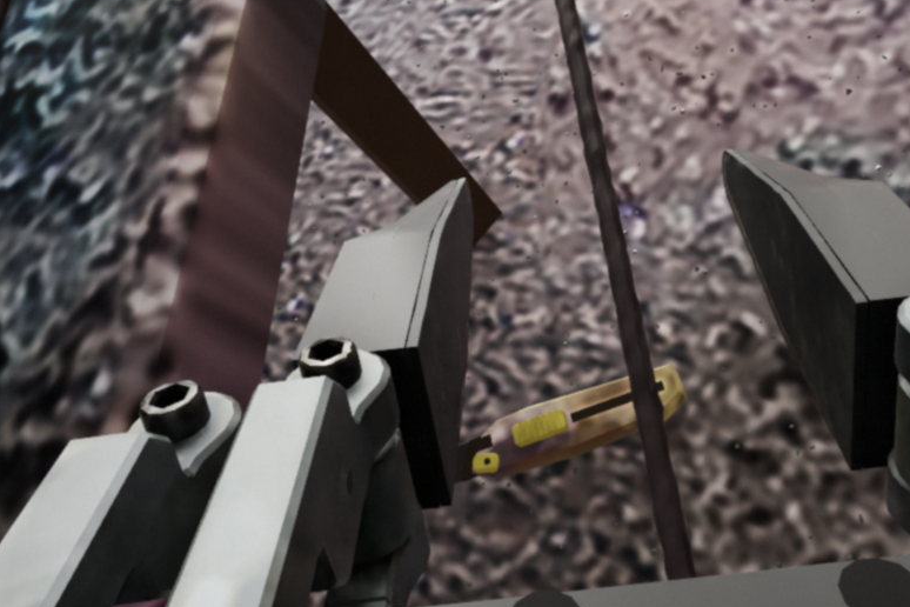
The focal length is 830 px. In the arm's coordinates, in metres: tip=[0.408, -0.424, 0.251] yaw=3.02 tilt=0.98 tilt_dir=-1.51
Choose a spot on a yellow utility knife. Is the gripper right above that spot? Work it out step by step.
Yellow utility knife: at (556, 424)
Spot straight below the gripper: (773, 482)
Gap right in the image ≈ -0.088 m
Gap up in the image ≈ 0.036 m
Image right, in the arm's axes = (cos(yaw), sin(yaw)) = (cos(3.02), sin(3.02)) = (-0.993, 0.121)
Image up, in the arm's axes = (-sin(yaw), cos(yaw)) = (-0.121, -0.993)
Move = gap right × image right + gap up × image up = -0.088 × (-0.993, 0.121) + 0.036 × (-0.121, -0.993) = (0.083, -0.046) m
New position = tip + move = (0.408, -0.424) + (0.083, -0.046) = (0.491, -0.470) m
Distance to move = √(0.083² + (-0.046)²) = 0.095 m
Lined up (within 0.02 m)? 0.095 ≥ 0.02, so no
